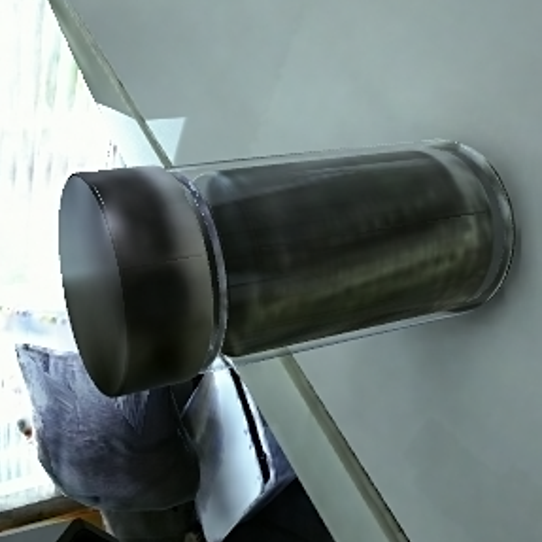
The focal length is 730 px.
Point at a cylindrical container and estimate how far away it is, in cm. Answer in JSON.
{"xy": [344, 231], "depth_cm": 14.1}
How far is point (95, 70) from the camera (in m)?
0.414
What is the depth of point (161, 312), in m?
0.125
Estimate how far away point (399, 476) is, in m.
0.213
